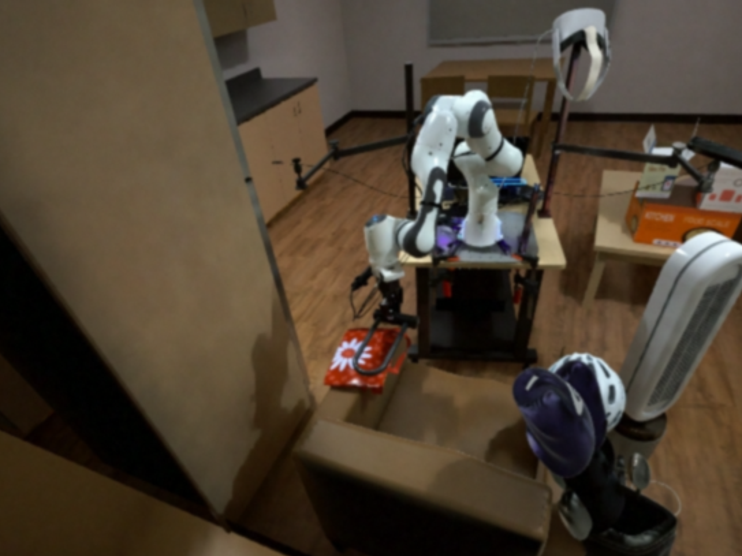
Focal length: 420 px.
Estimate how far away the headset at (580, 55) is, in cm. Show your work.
True size ≈ 20.6 cm
Opposite edges: (553, 57), (610, 53)
Size in pixels = √((610 − 553)² + (57 − 53)²) = 57 px
Distance from the camera = focal length × true size / size in pixels = 420 × 20.6 / 57 = 151.8 cm
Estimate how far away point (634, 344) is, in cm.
140.7
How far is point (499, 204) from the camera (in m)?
2.039
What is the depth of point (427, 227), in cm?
121.6
